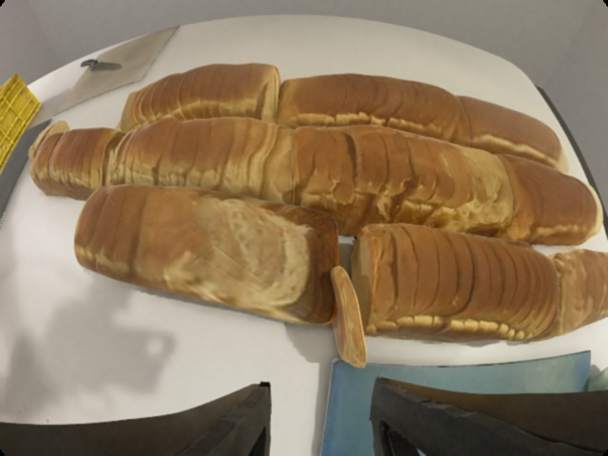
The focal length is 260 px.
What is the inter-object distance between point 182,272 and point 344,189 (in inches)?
6.73

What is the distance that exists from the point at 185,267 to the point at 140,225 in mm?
65

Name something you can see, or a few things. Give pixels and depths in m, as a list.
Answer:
- beige cutting board [91, 84]: 0.513 m
- sliced loaf [475, 275]: 0.196 m

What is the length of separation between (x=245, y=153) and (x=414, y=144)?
0.589ft

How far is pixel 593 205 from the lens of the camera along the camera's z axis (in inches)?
9.05

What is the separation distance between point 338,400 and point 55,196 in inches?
23.22

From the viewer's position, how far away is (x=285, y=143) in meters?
0.274

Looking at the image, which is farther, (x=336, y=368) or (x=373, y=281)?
(x=336, y=368)

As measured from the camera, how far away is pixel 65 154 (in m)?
0.274

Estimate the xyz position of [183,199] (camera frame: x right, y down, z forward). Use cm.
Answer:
(-11.8, -2.8, 23.6)

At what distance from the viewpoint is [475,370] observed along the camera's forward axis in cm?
21.9

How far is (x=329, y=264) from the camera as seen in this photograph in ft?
0.776

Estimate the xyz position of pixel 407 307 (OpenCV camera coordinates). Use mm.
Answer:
(91, 70, 208)

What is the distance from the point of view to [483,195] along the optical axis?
242mm

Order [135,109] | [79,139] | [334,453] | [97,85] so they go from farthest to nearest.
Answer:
[97,85], [135,109], [79,139], [334,453]

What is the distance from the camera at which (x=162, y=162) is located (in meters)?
0.267

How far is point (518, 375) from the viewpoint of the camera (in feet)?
0.682

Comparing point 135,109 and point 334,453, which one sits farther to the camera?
point 135,109
